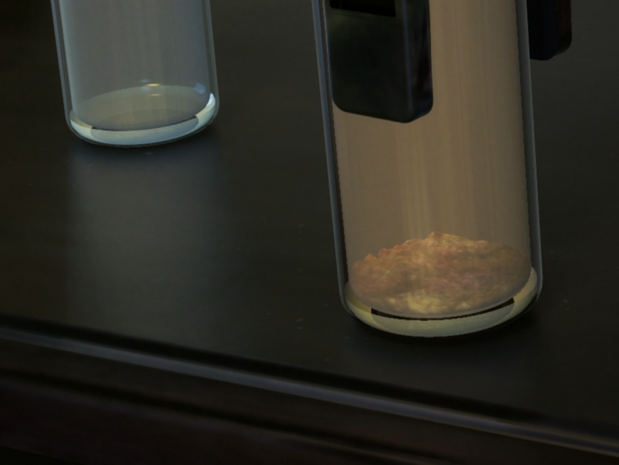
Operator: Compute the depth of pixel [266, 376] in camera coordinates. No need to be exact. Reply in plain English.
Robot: Pixel [266, 376] sits about 42 cm away.
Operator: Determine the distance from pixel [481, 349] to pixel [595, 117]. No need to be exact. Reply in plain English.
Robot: Estimated: 15 cm.
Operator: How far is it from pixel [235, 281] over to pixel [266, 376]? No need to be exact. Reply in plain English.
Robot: About 5 cm.
